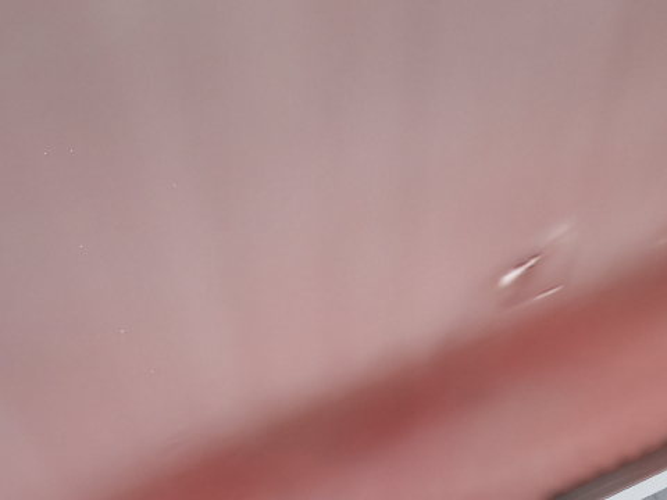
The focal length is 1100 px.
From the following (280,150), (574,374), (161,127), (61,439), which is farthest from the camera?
(574,374)

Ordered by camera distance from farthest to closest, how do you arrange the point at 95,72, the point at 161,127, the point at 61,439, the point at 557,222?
the point at 557,222
the point at 61,439
the point at 161,127
the point at 95,72

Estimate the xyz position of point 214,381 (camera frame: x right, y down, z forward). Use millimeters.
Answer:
(-85, 94, 784)

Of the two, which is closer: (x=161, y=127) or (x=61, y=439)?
(x=161, y=127)

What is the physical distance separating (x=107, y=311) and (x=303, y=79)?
19.4cm

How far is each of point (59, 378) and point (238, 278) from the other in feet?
0.42

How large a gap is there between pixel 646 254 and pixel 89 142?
1.849ft

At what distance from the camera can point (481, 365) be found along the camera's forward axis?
0.98 metres

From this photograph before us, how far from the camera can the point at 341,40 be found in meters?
0.56

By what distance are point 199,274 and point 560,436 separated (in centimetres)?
69.5

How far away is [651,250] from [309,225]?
1.269 ft

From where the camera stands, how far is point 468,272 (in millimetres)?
823

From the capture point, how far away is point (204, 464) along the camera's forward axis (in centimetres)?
88.7

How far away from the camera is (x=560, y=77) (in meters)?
0.67

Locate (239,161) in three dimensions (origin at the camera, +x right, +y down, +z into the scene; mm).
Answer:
(-51, -48, 599)

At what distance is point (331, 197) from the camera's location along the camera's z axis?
665mm

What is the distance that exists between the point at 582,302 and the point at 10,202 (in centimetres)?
56.8

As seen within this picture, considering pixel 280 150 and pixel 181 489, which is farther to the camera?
pixel 181 489

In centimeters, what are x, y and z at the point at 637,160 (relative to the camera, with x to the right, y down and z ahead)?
(22.1, -6.5, 79.8)

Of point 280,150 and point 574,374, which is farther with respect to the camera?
point 574,374

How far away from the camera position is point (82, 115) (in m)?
0.52

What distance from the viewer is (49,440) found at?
74.8 centimetres

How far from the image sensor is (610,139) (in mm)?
757
